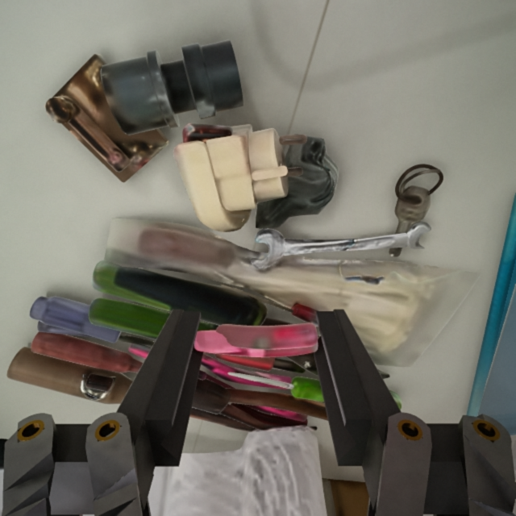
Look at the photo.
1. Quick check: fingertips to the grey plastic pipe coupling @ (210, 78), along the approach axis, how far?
46 mm
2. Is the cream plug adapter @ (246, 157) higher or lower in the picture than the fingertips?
higher
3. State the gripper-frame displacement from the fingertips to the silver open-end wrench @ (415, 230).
103 mm to the right; 16 mm up; 80 mm forward
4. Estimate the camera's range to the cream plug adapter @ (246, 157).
156 mm
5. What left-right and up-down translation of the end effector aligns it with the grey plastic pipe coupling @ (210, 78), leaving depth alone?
22 mm to the left; 102 mm up
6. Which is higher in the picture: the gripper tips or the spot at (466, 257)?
the spot at (466, 257)
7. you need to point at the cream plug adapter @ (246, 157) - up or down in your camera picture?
up
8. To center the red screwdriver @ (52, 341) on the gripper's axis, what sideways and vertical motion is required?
152 mm to the left; 68 mm down
